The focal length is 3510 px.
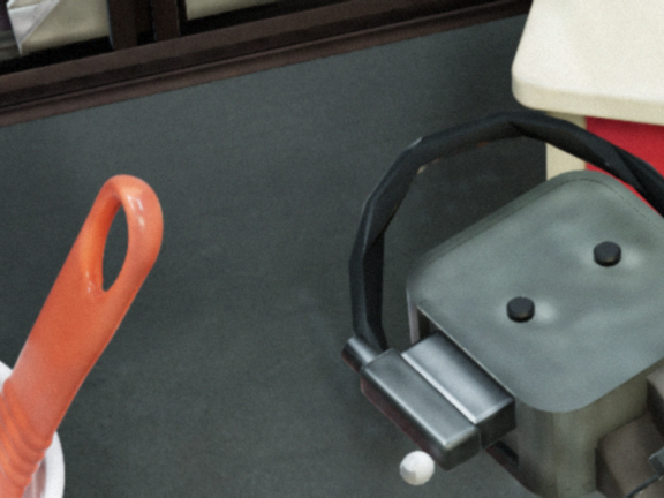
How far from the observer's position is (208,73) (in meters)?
1.034

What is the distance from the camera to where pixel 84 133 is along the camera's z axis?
3.354 feet

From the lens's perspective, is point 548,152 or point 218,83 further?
point 218,83

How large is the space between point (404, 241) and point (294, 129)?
5.8 centimetres

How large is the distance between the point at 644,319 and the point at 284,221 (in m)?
0.381

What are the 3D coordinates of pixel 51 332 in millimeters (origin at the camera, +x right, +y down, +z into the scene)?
(-61, 18, 761)

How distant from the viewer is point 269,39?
103.9 cm

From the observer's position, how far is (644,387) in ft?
2.009

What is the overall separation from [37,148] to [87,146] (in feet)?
0.048

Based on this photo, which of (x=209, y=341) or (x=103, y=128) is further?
(x=103, y=128)

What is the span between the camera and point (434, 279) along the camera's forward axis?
24.71 inches

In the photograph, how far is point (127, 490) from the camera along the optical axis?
0.921 metres

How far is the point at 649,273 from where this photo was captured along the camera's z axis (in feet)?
2.049

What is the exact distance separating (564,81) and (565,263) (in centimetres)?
23.9

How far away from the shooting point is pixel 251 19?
102.6cm

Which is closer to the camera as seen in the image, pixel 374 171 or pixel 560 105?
pixel 560 105

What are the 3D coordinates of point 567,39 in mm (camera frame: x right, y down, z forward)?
(59, -52, 873)
